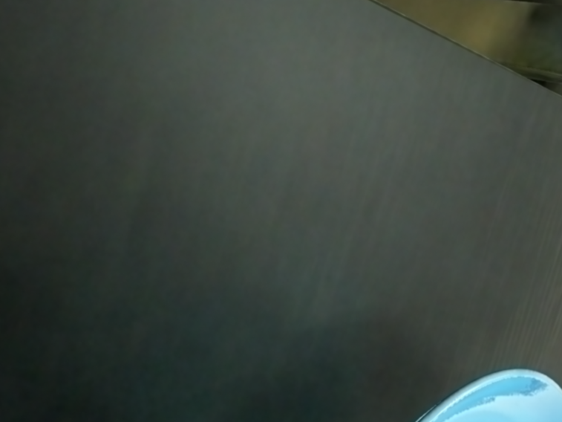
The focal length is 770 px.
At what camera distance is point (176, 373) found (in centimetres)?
16.8

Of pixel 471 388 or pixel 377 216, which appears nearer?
pixel 471 388

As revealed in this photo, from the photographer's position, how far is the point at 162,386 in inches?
6.54

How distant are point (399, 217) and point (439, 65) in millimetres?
40

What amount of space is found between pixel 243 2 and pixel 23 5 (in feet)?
0.146

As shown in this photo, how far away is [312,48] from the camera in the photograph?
0.550 feet

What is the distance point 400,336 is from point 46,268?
0.113 metres

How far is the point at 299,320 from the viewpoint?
189 millimetres

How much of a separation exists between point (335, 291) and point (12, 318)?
0.276 ft

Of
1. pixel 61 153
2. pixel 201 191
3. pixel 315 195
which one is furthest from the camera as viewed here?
pixel 315 195

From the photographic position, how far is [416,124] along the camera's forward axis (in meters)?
0.197

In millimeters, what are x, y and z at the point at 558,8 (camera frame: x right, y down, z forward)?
(249, -181, 694)

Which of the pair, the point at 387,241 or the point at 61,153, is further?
the point at 387,241

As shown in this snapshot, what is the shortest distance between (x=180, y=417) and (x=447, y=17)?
0.682 m

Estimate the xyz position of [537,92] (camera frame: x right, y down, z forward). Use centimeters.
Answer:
(7.6, -3.5, 23.0)

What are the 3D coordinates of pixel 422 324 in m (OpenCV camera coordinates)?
(0.042, 0.033, 0.225)

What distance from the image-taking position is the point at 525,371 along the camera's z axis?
0.168 meters

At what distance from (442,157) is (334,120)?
4.4cm

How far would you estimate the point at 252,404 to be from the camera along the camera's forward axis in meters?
0.186

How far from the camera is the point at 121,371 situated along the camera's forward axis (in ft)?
0.518

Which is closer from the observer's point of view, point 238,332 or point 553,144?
point 238,332

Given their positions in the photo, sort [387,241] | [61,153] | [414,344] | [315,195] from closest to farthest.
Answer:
[61,153] < [315,195] < [387,241] < [414,344]

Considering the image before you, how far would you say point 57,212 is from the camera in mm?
139
